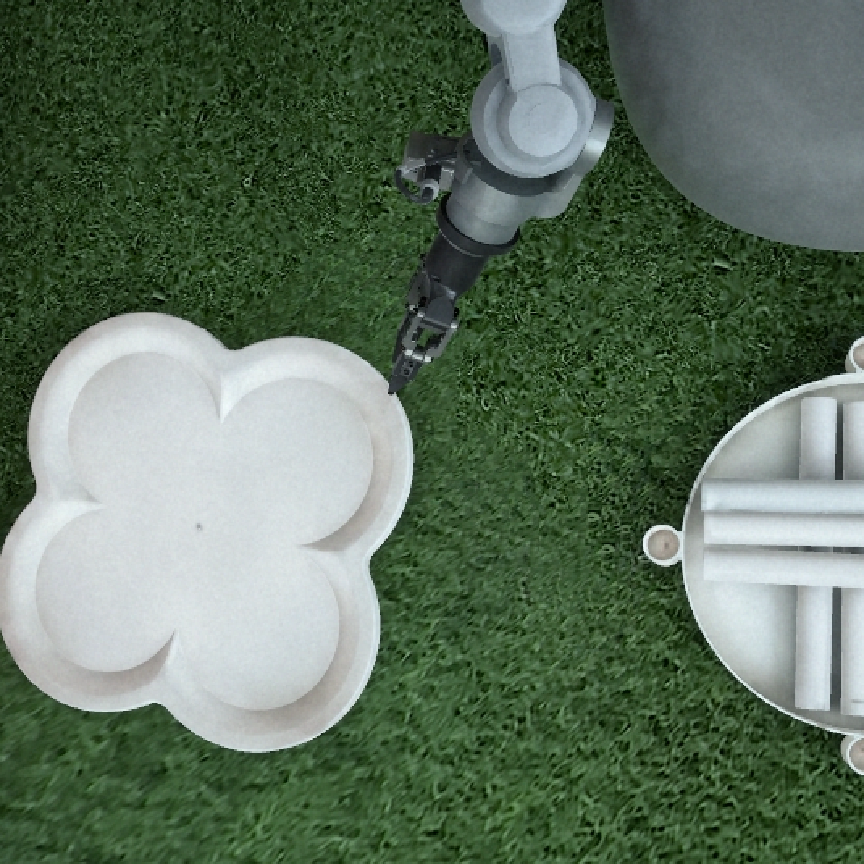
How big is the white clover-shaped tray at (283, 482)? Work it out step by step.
True span ≈ 37.0 cm
Edge pixels: (167, 708), (239, 348)
Span in the image = √((239 - 167)² + (708 - 348)²) = 367 px
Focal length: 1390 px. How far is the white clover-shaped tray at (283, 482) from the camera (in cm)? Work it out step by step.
Depth = focal length · true span / span in the image = 1390 · 37.0 / 367 = 140.1 cm
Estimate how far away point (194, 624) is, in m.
1.409
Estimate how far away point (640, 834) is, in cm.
128.5
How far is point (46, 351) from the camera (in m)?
1.513
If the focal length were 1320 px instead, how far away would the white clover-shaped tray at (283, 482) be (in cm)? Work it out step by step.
Depth = focal length · true span / span in the image = 1320 · 37.0 / 367 = 133.1 cm
